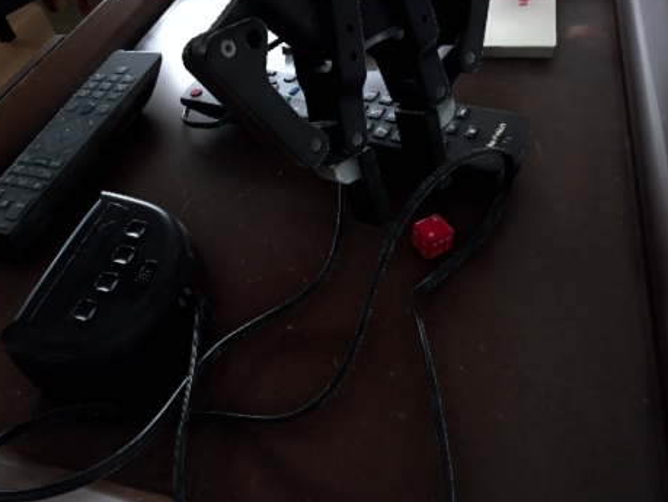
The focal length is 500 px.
the dark grey remote at [44, 166] ↔ the black electronic gadget at [122, 252] distance	12.6 cm
camera range to the black electronic gadget at [122, 252]	21.5 cm
true distance the point at [593, 101] to the point at [502, 121]	8.3 cm
sensor-to-dark grey remote at [44, 166] distance	29.3 cm
range the point at [188, 384] to the point at [99, 175]	19.7 cm
greater camera distance (the point at [502, 121], the point at [106, 80])	the point at [106, 80]
the point at [188, 384]-the point at [99, 175] closer to camera	the point at [188, 384]
